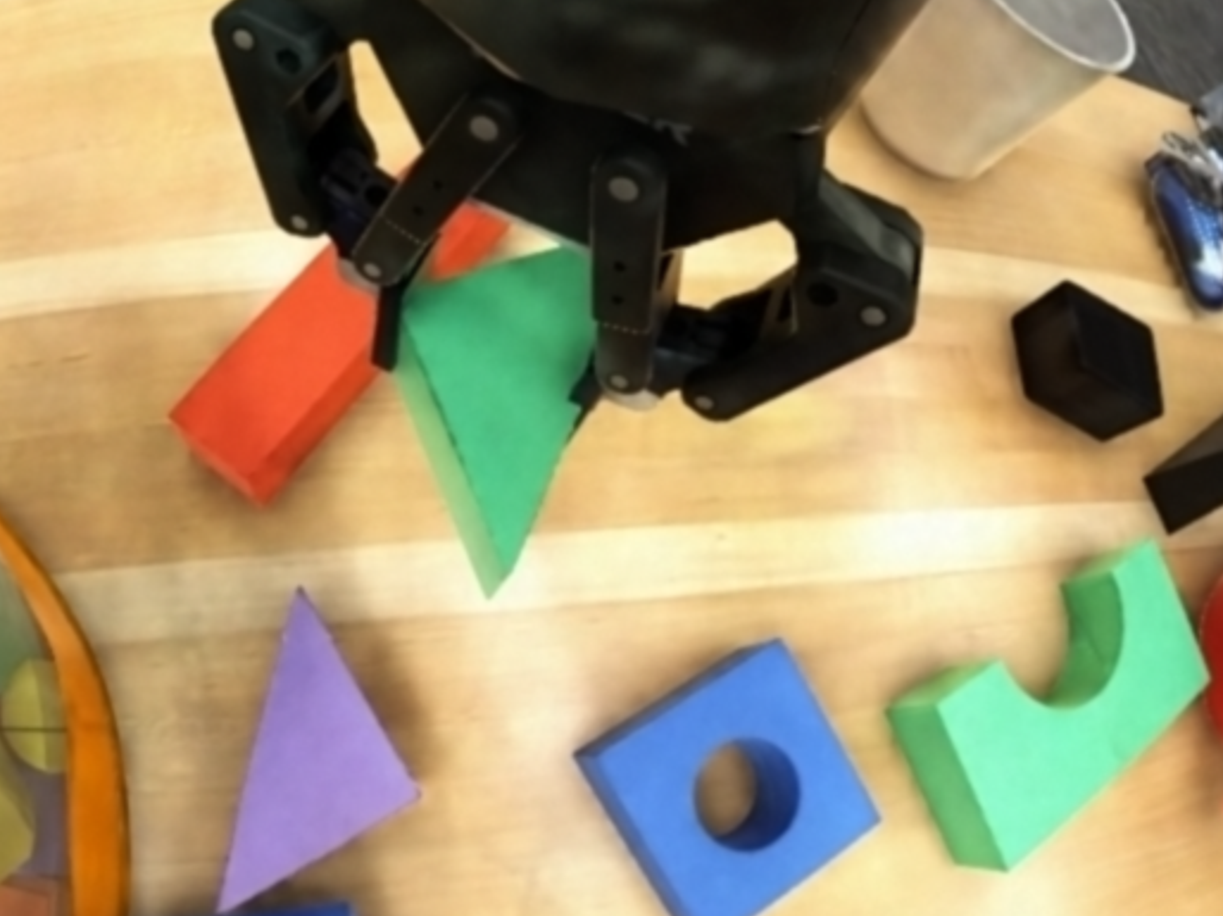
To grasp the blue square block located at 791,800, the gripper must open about 7.9 centimetres.
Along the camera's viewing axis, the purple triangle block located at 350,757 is 25.1 centimetres out.
